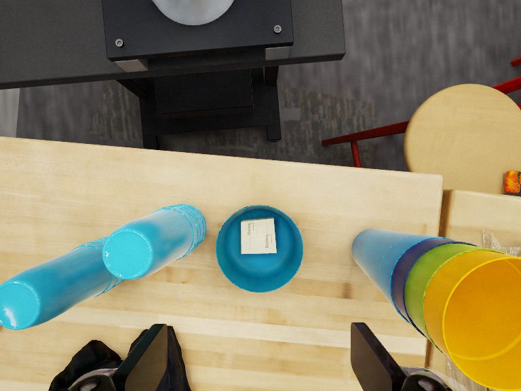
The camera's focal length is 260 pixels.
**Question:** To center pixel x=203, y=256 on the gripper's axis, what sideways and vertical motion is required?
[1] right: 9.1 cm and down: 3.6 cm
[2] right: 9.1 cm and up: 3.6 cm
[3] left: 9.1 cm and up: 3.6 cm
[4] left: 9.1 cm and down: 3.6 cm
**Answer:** 4

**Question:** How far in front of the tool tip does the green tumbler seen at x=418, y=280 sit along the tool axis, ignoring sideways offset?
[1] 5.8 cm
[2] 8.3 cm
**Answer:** 2

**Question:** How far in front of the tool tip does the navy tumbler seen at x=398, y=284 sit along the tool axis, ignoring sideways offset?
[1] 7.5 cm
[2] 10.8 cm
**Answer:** 2

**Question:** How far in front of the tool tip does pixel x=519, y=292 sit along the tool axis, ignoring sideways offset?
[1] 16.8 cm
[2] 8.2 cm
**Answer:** 2

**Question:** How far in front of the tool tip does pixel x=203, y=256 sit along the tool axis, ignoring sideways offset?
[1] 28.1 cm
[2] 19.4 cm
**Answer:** 1

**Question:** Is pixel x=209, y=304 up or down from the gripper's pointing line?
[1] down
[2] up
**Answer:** 1

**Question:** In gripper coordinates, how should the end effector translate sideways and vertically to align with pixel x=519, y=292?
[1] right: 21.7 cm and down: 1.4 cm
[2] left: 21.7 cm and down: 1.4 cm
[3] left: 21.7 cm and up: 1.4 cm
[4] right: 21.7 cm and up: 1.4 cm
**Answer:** 1

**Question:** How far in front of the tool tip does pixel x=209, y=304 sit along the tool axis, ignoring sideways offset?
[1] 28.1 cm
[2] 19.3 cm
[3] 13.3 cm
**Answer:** 1

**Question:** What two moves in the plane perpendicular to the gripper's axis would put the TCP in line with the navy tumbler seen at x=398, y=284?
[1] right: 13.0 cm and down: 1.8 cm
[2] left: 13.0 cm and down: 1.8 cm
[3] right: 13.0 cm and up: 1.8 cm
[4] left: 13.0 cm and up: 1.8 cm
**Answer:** 1

